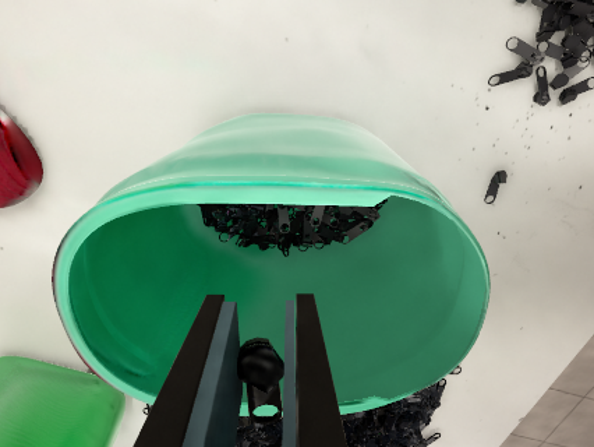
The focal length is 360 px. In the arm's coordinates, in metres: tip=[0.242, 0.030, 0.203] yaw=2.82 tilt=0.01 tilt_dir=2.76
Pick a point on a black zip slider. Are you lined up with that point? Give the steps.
Black zip slider: pixel (551, 49)
Spot straight below the gripper: (280, 144)
Offset right in the picture: about 0.207 m
Offset up in the picture: about 0.073 m
Picture right, in the arm's axes = (cos(yaw), sin(yaw)) = (cos(2.82), sin(2.82)) = (-0.949, 0.316)
Picture up, in the arm's axes = (-sin(yaw), cos(yaw)) = (-0.316, -0.949)
Move = offset right * picture right + offset up * picture up = 0.207 * (-0.949, 0.316) + 0.073 * (-0.316, -0.949) = (-0.220, -0.004) m
Goal = tip + move = (0.242, 0.030) + (-0.220, -0.004) = (0.022, 0.026) m
Length of the move = sqrt((-0.220)^2 + (-0.004)^2) = 0.220 m
Lined up (within 0.02 m)? 0.220 >= 0.02, so no
